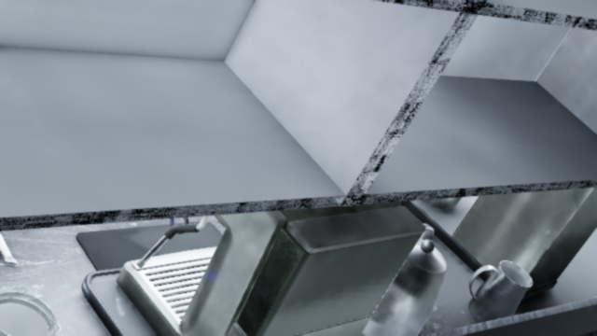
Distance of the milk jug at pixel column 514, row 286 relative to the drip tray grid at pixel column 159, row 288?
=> Approximately 2.7 ft.
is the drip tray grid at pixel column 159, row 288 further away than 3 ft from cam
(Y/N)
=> Y.
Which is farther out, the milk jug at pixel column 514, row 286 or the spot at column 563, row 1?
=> The milk jug at pixel column 514, row 286.
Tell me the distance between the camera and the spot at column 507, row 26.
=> Approximately 6.6 ft.
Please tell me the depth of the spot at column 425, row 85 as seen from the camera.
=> Approximately 4.6 ft.
